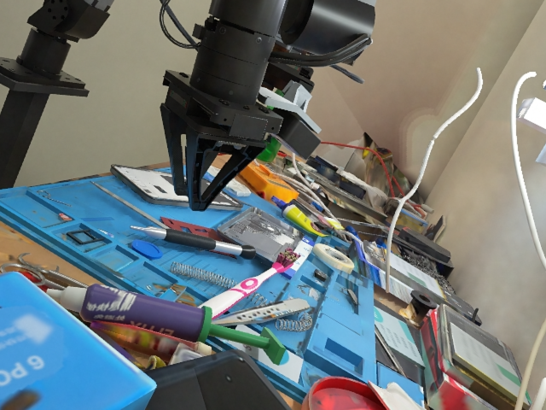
What's the straight distance from the yellow glue tube at (x=292, y=213) over to the purple flux tube at (x=133, y=312)? Answer: 45.0 cm
What's the straight distance from the disassembled phone at (x=159, y=187) over to the silver black screwdriver at (x=231, y=248)? Answer: 13.5 cm
What's the straight distance from the spot at (x=342, y=207) over to the spot at (x=377, y=201)? Answer: 29.4 cm
